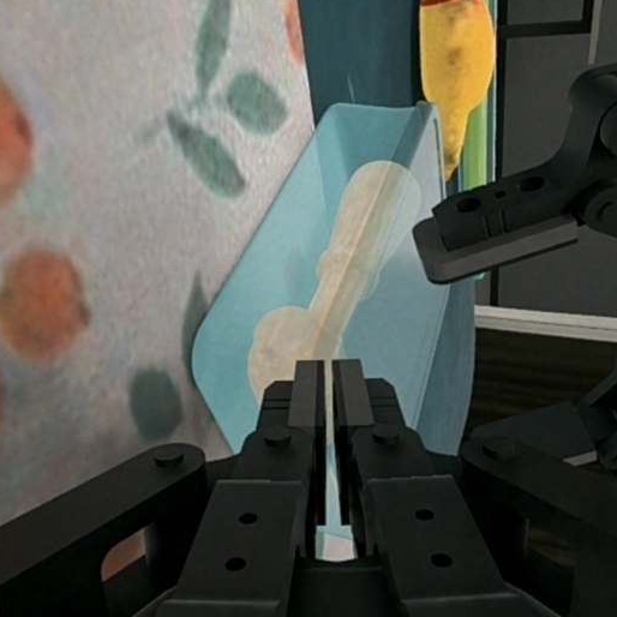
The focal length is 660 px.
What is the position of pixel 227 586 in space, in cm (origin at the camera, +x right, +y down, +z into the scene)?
(-0.9, 3.1, 7.2)

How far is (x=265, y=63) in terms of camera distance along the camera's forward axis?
20.6cm

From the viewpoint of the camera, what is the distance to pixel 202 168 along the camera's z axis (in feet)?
0.58

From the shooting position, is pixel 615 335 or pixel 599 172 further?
pixel 615 335

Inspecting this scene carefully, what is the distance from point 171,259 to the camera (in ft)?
0.55

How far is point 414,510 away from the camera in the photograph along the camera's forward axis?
85 millimetres

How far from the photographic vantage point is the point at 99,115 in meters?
0.14

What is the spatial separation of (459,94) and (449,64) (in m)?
0.02

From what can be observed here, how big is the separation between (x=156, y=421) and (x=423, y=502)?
0.10 meters

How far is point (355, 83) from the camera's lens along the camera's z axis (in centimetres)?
29.0

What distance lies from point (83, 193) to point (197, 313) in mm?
53

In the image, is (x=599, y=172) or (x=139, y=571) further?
(x=599, y=172)

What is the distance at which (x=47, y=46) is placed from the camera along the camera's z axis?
124mm

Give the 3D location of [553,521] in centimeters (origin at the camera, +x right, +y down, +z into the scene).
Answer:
(3.6, 3.1, 9.4)

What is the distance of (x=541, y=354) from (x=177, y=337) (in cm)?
68.0

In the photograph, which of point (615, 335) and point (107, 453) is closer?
point (107, 453)

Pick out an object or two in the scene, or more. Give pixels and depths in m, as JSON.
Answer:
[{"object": "clear blue plastic box", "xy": [293, 299], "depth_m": 0.179}]

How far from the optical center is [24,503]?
0.13m
